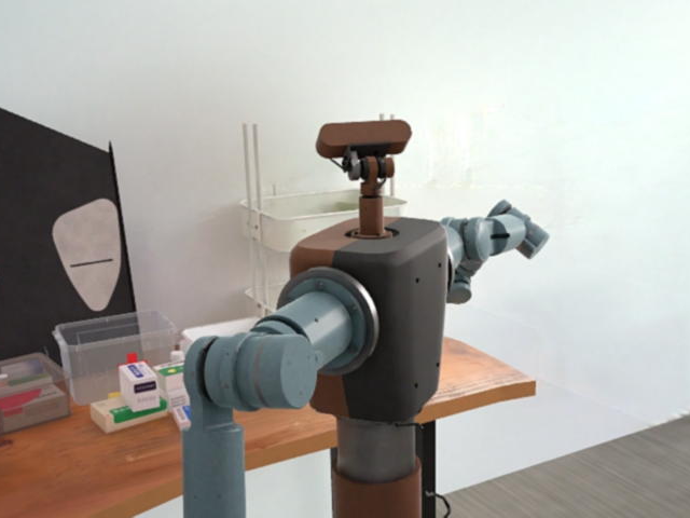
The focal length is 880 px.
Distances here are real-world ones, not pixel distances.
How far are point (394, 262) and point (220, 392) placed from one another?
350 millimetres

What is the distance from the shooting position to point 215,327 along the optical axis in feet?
7.70

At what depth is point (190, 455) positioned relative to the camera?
1.12 metres

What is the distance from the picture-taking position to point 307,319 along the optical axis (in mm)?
1201

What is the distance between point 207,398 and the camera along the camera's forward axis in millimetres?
1130

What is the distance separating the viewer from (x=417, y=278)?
1.37 meters

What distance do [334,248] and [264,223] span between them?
3.200 feet

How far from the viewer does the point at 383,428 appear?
4.783 ft

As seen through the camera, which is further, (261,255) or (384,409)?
(261,255)

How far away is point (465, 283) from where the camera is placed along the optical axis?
216.8 centimetres

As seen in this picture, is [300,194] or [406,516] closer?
[406,516]

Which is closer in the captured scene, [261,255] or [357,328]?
[357,328]

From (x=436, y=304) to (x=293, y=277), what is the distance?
0.28m

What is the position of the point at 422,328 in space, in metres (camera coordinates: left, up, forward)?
(-0.125, -0.112, 1.415)

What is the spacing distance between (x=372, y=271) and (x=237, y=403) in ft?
1.03

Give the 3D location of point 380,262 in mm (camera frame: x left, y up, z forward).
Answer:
(-52, -6, 1300)

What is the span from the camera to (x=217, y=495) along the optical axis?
1112mm
